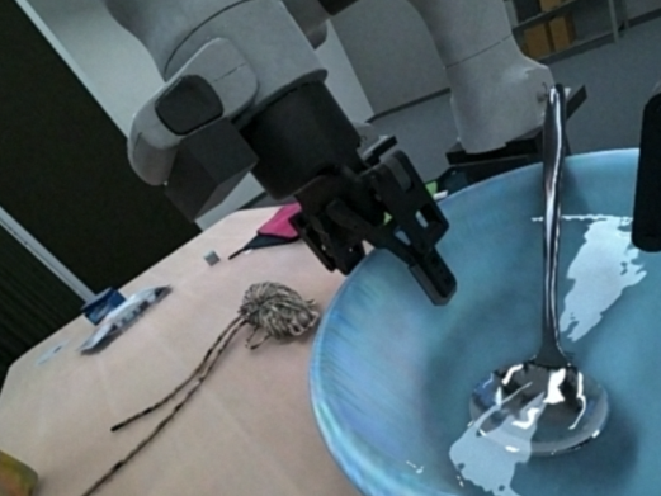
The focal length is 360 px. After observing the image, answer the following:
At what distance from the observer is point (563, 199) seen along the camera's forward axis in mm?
250

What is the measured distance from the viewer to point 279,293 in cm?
46.3

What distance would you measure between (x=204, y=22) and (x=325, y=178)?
0.101 metres

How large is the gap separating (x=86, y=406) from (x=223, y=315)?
21.8 centimetres

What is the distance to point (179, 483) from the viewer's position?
33.4cm

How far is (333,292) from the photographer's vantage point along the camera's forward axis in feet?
1.546

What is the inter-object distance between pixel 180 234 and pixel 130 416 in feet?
4.525

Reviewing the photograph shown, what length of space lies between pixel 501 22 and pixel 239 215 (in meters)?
0.963

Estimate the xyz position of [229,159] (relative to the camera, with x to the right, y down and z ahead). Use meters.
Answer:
(-0.046, -0.043, 0.183)

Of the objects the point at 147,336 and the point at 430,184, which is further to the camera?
the point at 147,336

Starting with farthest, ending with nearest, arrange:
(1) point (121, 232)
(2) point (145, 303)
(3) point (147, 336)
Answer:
1. (1) point (121, 232)
2. (2) point (145, 303)
3. (3) point (147, 336)

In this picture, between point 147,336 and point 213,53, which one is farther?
point 147,336

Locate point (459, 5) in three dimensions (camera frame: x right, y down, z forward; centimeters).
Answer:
(18.0, -33.3, 46.9)

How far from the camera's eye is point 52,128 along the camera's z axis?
1.516 metres

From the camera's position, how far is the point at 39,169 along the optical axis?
1.497 meters

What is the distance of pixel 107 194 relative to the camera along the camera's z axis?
1.612 m

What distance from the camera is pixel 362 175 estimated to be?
0.218 meters
